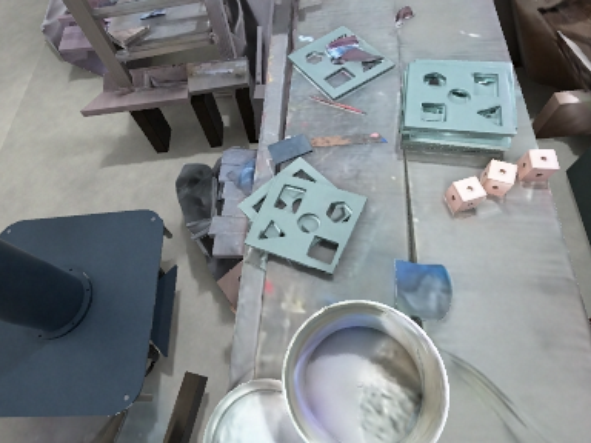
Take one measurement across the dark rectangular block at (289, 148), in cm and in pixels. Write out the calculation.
True size ≈ 5.9 cm
Endpoints: (271, 155), (307, 142)
Apparent size = sqrt((307 - 271)^2 + (155 - 142)^2) = 38 px
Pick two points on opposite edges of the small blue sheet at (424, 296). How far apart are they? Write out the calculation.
True size ≈ 6.7 cm
Endpoints: (424, 264), (424, 321)
Apparent size = 321 - 264 = 57 px
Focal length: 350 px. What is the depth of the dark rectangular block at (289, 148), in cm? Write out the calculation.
Depth = focal length * true size / apparent size = 350 * 5.9 / 38 = 54.3 cm
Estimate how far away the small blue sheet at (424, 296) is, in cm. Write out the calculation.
Depth = focal length * true size / apparent size = 350 * 6.7 / 57 = 41.1 cm
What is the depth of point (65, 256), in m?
0.995
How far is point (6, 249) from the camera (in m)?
0.709
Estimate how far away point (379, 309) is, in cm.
30.2
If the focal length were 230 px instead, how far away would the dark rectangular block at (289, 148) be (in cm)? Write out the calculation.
Depth = focal length * true size / apparent size = 230 * 5.9 / 38 = 35.7 cm
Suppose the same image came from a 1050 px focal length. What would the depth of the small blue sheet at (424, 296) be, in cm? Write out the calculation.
Depth = focal length * true size / apparent size = 1050 * 6.7 / 57 = 123.4 cm
